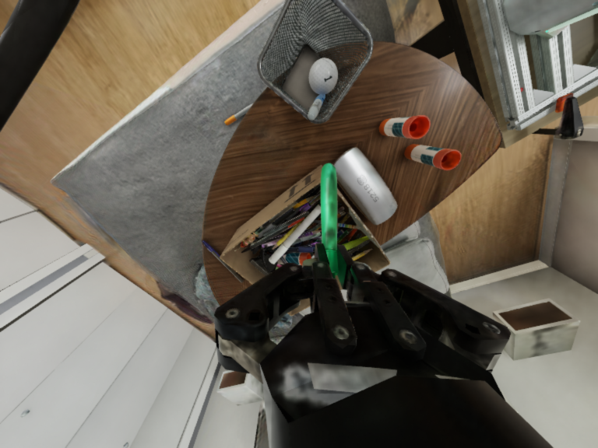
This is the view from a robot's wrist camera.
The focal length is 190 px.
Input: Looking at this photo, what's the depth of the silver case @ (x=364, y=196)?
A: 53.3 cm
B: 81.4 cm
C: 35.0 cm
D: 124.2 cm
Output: C
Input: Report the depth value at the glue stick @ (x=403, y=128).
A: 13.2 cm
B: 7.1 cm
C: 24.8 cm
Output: C
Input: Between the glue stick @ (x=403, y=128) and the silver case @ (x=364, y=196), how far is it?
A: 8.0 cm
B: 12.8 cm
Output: B
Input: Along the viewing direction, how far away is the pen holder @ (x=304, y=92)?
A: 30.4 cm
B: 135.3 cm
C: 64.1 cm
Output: A
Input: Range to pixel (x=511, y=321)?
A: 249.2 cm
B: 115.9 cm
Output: B
